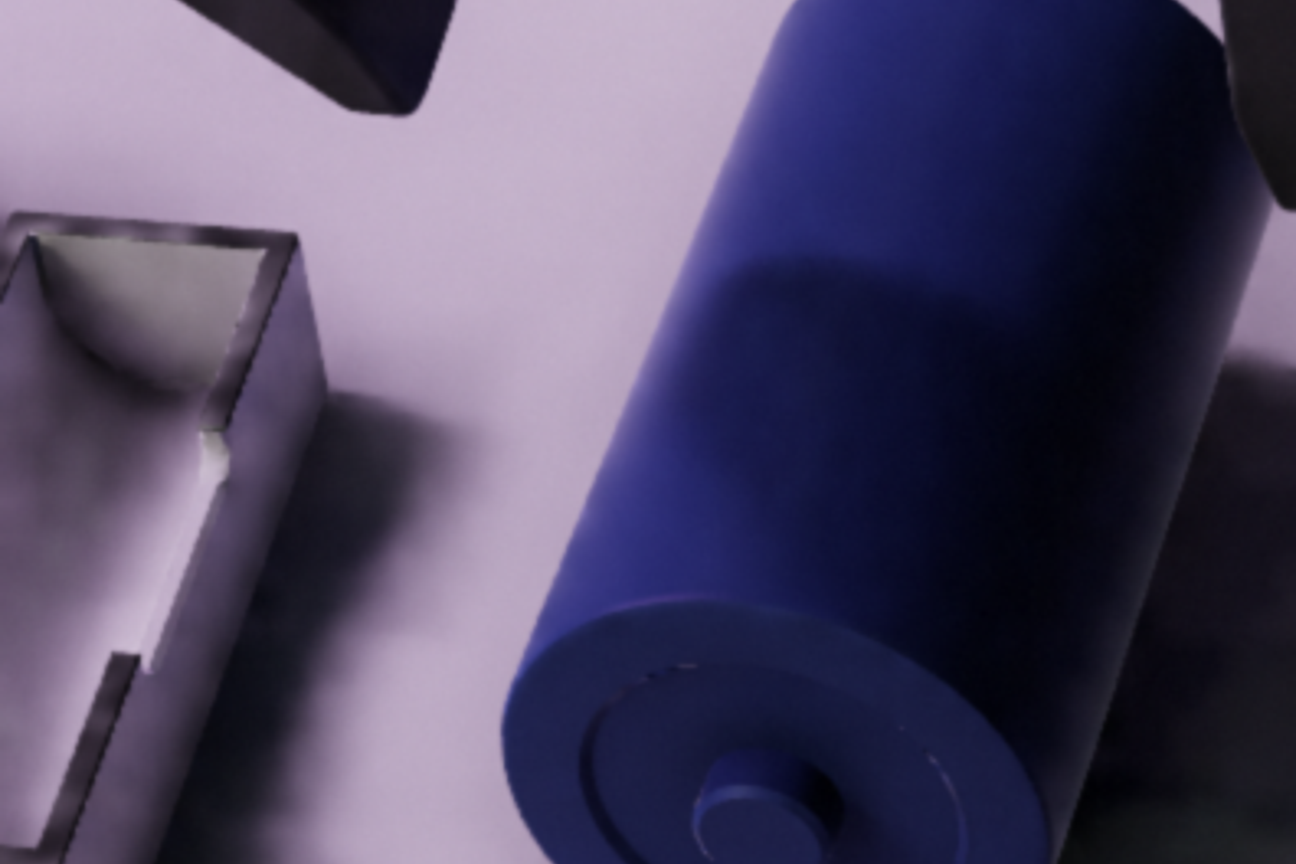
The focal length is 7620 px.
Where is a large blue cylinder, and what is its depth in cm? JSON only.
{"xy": [855, 463], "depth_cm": 42.7}
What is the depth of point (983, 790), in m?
0.426
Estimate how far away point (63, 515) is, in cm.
47.2
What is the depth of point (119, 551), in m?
0.471
